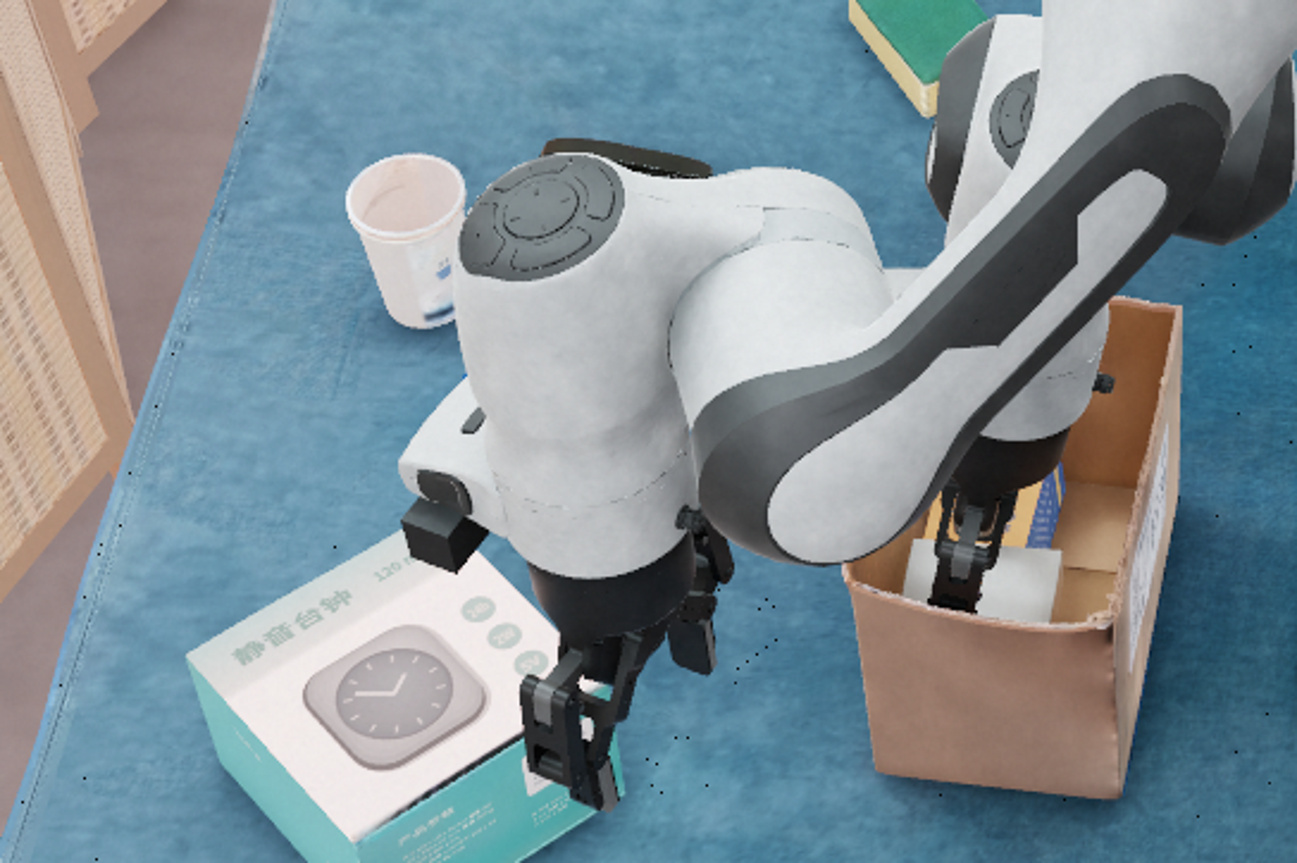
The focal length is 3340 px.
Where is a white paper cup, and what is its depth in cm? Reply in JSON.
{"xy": [413, 272], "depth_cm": 207.2}
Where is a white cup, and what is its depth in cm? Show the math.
Pixel: (437, 184)
Endpoints: (346, 195), (464, 195)
Size in the image = 464 - 346 = 118 px
Real size ≈ 7.4 cm
Distance = focal length · real size / size in the image = 3340 · 7.4 / 118 = 209.5 cm
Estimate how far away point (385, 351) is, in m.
2.106
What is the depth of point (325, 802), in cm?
176.1
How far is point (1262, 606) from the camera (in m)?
1.911
